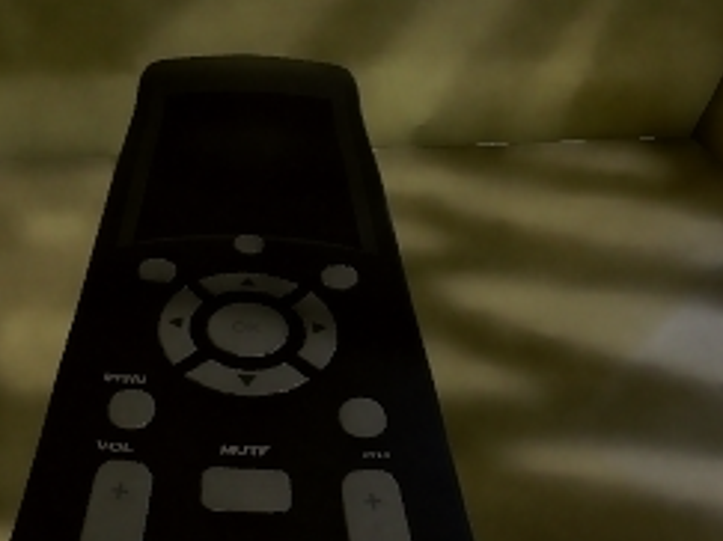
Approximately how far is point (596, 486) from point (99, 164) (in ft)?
0.65

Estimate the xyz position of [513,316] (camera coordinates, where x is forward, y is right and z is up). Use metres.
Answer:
(0.207, 0.041, -0.014)

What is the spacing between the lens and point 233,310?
0.318ft

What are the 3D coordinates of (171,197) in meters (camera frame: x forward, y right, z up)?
(0.122, -0.039, 0.014)

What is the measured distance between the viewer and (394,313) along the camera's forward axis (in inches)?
4.19

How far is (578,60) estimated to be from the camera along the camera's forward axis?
0.28 metres

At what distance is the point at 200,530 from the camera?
6.8cm

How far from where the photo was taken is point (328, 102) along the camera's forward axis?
0.560ft

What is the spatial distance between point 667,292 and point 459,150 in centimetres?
9.8

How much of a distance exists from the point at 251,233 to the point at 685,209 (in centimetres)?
20.3

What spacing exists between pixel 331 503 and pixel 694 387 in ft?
0.49

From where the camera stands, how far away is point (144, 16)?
21.6 cm

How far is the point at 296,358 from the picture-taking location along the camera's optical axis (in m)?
0.09

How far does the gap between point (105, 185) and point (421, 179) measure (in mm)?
121

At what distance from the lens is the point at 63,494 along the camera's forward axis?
0.07 meters

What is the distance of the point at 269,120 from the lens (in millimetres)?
156

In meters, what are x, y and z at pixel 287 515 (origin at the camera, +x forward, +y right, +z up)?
(0.072, -0.009, -0.028)

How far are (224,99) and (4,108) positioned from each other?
117 mm
